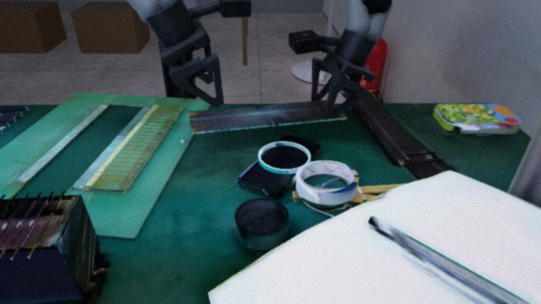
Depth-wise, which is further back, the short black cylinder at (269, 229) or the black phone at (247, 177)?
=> The black phone
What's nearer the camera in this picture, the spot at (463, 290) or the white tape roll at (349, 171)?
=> The spot at (463, 290)
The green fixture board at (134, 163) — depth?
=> 0.579 metres
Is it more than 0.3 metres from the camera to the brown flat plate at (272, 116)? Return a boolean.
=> True
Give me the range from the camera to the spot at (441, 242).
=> 0.361 metres
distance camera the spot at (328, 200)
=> 0.497 metres
